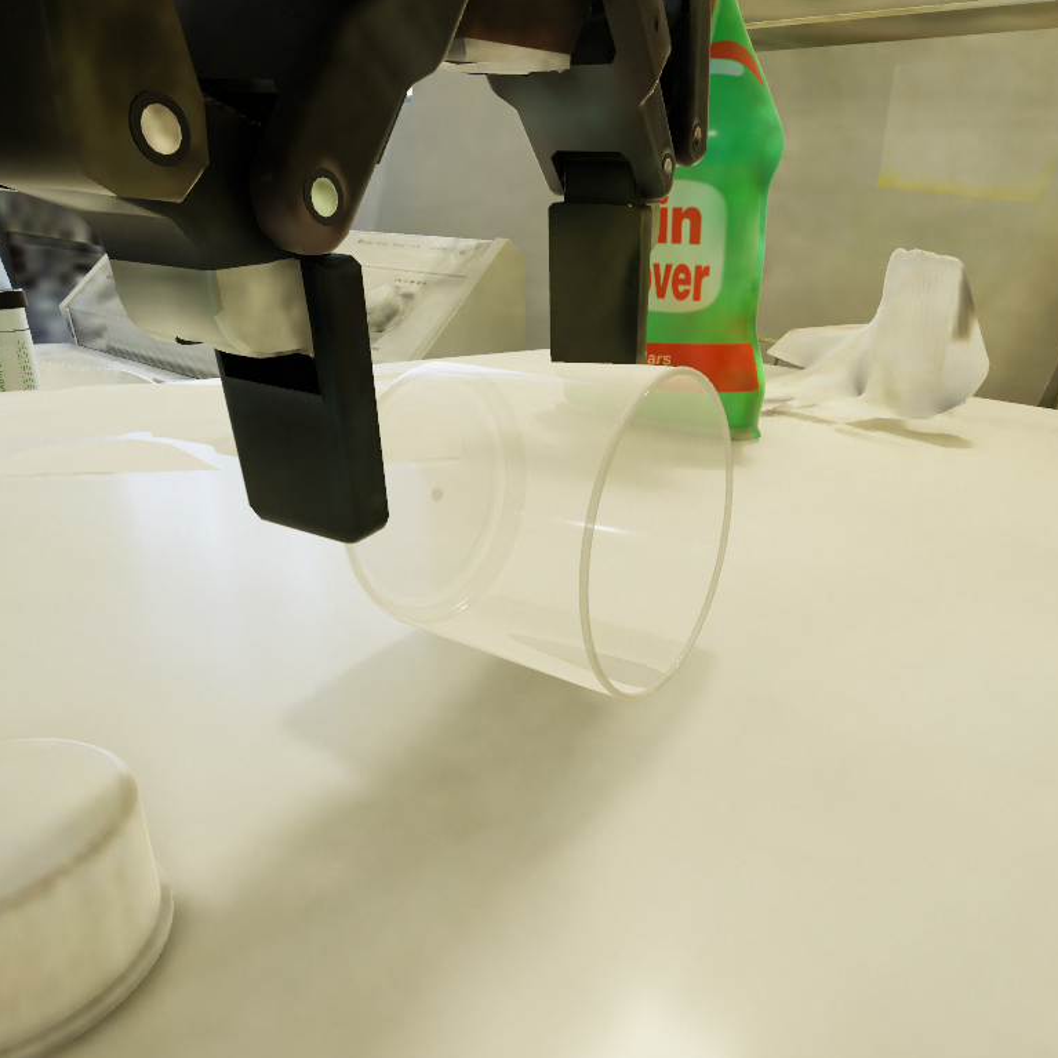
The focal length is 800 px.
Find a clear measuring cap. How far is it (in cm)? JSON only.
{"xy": [559, 490], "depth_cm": 13.3}
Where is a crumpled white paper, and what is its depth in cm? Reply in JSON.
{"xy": [912, 342], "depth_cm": 43.2}
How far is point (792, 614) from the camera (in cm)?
20.7
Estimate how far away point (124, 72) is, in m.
0.066
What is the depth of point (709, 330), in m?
0.374
